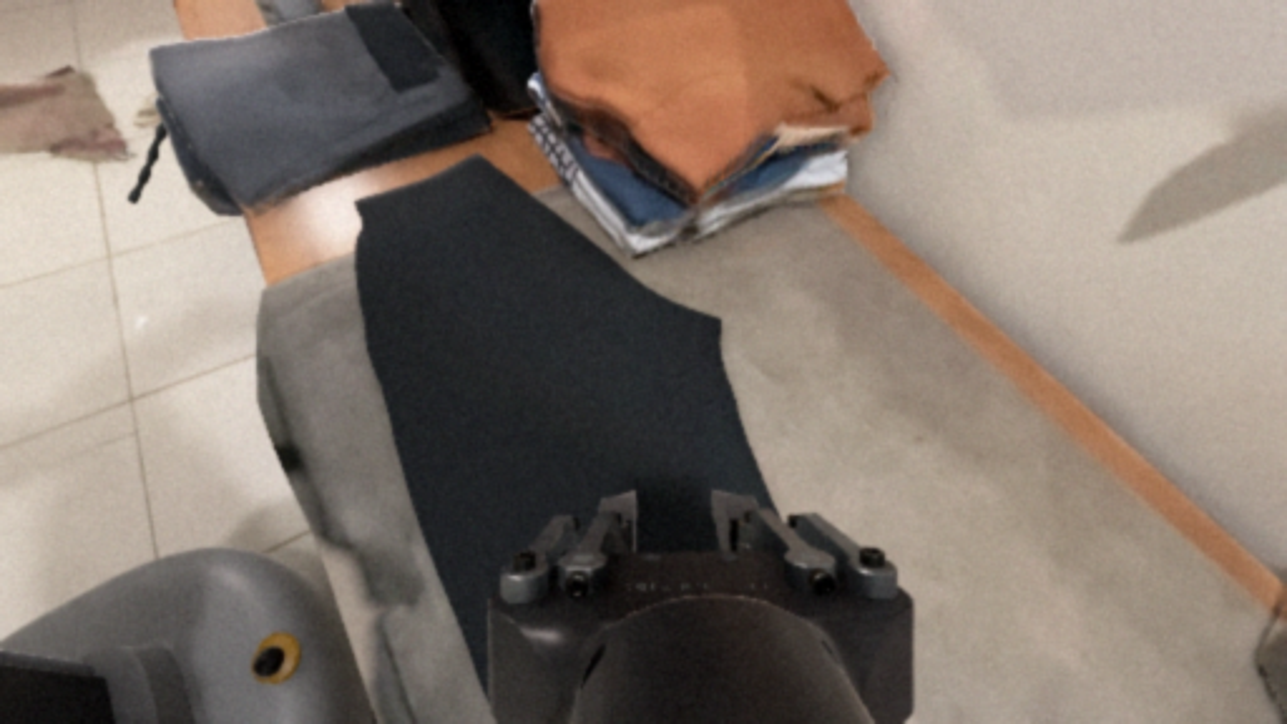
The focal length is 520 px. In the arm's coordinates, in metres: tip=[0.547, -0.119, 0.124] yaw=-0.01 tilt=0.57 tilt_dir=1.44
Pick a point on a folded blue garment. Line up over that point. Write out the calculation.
Folded blue garment: pixel (614, 177)
Spot straight below the gripper: (657, 537)
Gap right in the picture ≈ -0.029 m
Gap up in the picture ≈ 0.247 m
Picture right, in the arm's axes = (cos(yaw), sin(yaw)) = (cos(-0.01), sin(-0.01)) = (1.000, -0.010)
Picture up, in the arm's axes = (-sin(yaw), cos(yaw)) = (0.010, 1.000)
Move = gap right × picture right + gap up × picture up = -0.029 × (1.000, -0.010) + 0.247 × (0.010, 1.000) = (-0.027, 0.247) m
New position = tip + move = (0.547, -0.119) + (-0.027, 0.247) = (0.520, 0.128) m
Length of the move = √((-0.027)² + 0.247²) = 0.248 m
Lined up before the move (within 0.02 m)? 0.248 ≥ 0.02, so no
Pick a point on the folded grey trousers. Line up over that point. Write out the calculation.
Folded grey trousers: pixel (270, 114)
Spot straight below the gripper: (657, 537)
Gap right in the picture ≈ -0.303 m
Gap up in the picture ≈ 0.314 m
Picture right, in the arm's axes = (cos(yaw), sin(yaw)) = (cos(-0.01), sin(-0.01)) = (1.000, -0.010)
Picture up, in the arm's axes = (-sin(yaw), cos(yaw)) = (0.010, 1.000)
Move = gap right × picture right + gap up × picture up = -0.303 × (1.000, -0.010) + 0.314 × (0.010, 1.000) = (-0.300, 0.317) m
New position = tip + move = (0.547, -0.119) + (-0.300, 0.317) = (0.247, 0.198) m
Length of the move = √((-0.300)² + 0.317²) = 0.436 m
Lined up before the move (within 0.02 m)? 0.436 ≥ 0.02, so no
